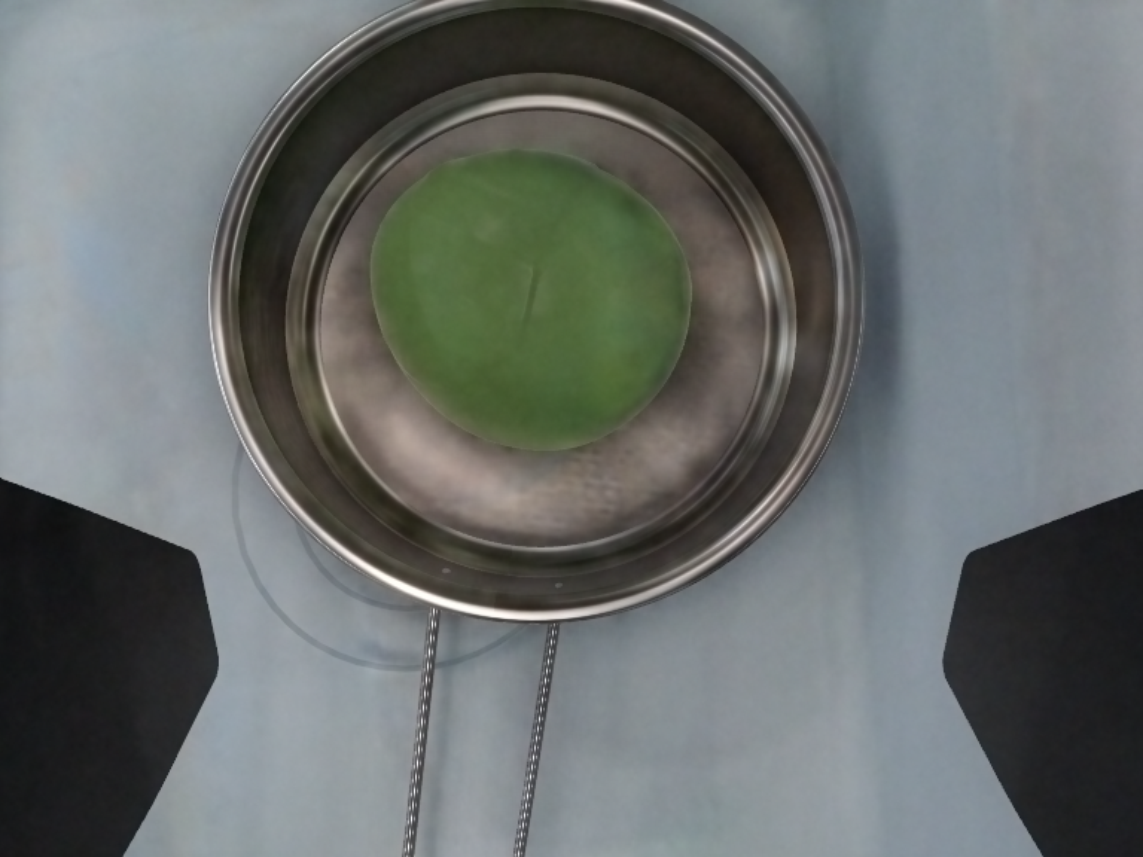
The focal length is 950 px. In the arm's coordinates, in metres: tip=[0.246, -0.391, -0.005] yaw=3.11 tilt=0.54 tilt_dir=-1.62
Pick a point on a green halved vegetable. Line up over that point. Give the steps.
Green halved vegetable: pixel (479, 298)
Going straight down, the gripper lands at: (572, 553)
Gap right in the picture ≈ -0.014 m
Gap up in the picture ≈ 0.039 m
Picture right, in the arm's axes = (cos(yaw), sin(yaw)) = (cos(3.11), sin(3.11)) = (-1.000, 0.032)
Picture up, in the arm's axes = (-sin(yaw), cos(yaw)) = (-0.032, -1.000)
Move = gap right * picture right + gap up * picture up = -0.014 * (-1.000, 0.032) + 0.039 * (-0.032, -1.000) = (0.013, -0.039) m
Target = tip + move = (0.246, -0.391) + (0.013, -0.039) = (0.259, -0.430) m
Distance to move = sqrt(0.013^2 + (-0.039)^2) = 0.041 m
Lined up before moving (within 0.02 m)? 0.041 >= 0.02, so no
